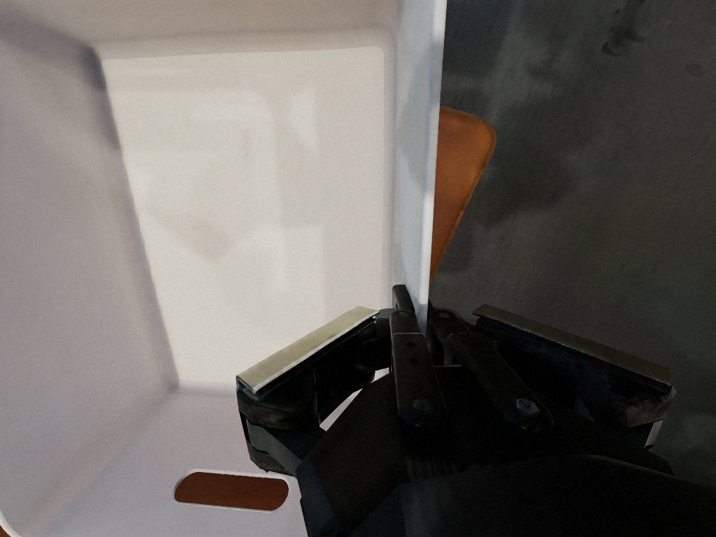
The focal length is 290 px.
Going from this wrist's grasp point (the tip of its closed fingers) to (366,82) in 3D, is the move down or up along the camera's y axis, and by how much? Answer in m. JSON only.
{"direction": "up", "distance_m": 0.171}

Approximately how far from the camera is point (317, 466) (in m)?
0.06

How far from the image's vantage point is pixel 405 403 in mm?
72

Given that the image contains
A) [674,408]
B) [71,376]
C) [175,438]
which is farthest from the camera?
[674,408]

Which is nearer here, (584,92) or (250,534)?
(250,534)

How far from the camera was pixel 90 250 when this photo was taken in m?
0.26

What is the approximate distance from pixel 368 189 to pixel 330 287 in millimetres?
106

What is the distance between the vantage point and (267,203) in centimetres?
28.0

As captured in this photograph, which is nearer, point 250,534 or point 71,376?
point 250,534

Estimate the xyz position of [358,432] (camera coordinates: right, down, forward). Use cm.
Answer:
(0.0, 4.1, 7.3)

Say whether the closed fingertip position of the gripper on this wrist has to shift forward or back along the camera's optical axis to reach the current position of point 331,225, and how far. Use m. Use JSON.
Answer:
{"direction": "forward", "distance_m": 0.108}

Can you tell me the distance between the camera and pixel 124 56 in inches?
9.78

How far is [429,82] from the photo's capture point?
10.0 cm

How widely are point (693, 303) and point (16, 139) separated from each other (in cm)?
184.3

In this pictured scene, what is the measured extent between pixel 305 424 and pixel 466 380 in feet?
0.16

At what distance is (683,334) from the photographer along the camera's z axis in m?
1.19

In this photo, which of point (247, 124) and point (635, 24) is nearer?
point (247, 124)

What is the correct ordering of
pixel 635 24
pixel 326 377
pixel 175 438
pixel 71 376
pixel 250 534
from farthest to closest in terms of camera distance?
pixel 635 24
pixel 175 438
pixel 71 376
pixel 250 534
pixel 326 377

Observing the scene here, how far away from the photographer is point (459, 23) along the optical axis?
0.87 meters

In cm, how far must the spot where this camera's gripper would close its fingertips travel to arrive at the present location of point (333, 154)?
15.8

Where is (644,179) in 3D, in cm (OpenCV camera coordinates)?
(98.3, -30.6, 99.4)

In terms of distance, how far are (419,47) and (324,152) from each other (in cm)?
15.2

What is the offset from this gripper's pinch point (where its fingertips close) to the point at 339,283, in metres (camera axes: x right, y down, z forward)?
(-0.048, -0.003, 0.126)

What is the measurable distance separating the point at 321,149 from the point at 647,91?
1.22 metres

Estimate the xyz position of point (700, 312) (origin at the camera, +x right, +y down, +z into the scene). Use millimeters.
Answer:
(1366, 174, 1156)

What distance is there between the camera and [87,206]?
256 millimetres

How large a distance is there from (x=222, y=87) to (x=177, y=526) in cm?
35.9
